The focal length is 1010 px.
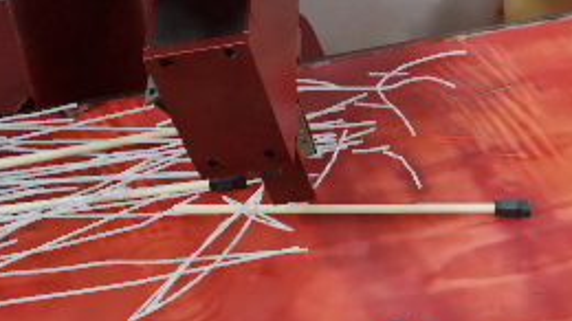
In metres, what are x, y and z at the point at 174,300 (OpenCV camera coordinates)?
(-0.057, 0.073, 0.542)

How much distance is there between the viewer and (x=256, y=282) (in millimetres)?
549

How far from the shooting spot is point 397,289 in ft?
1.78

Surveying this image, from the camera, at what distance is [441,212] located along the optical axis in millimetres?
576

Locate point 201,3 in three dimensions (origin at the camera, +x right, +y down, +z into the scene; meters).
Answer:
(-0.034, -0.065, 0.428)

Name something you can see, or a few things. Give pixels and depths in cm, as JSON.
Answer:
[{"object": "cream rod", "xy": [509, 205], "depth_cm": 57.2}]

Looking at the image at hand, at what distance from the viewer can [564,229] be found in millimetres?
568

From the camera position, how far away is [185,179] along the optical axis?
1.974ft

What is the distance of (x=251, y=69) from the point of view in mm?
413

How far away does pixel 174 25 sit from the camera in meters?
0.42

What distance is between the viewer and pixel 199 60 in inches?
16.17
